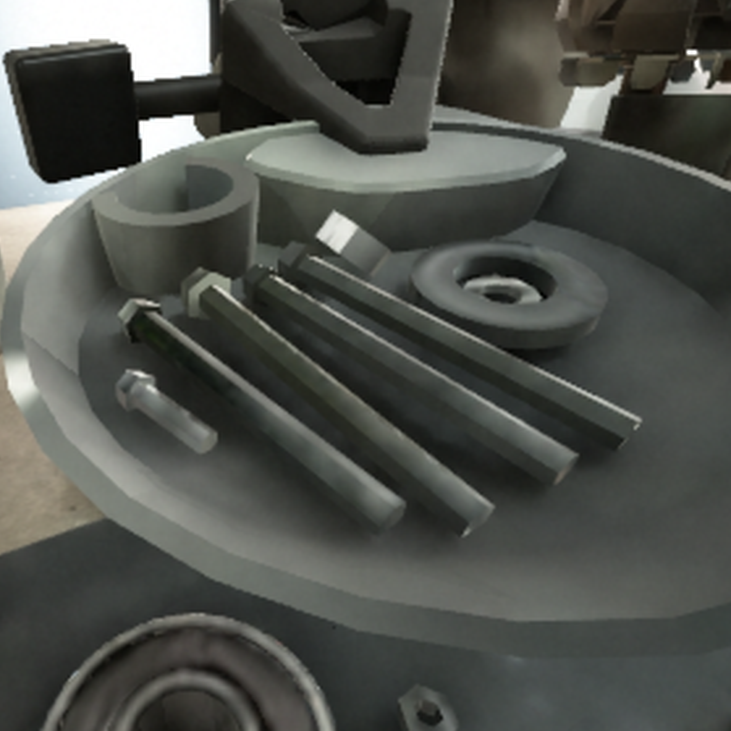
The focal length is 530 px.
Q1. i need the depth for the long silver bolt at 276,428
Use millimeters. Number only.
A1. 70

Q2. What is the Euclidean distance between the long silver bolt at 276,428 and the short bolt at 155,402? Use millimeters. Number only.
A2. 18

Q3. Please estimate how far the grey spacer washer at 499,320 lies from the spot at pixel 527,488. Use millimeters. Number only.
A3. 31

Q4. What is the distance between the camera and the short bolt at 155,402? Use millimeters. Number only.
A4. 72

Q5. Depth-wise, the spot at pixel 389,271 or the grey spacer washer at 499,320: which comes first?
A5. grey spacer washer at 499,320

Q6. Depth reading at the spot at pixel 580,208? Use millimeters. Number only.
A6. 135

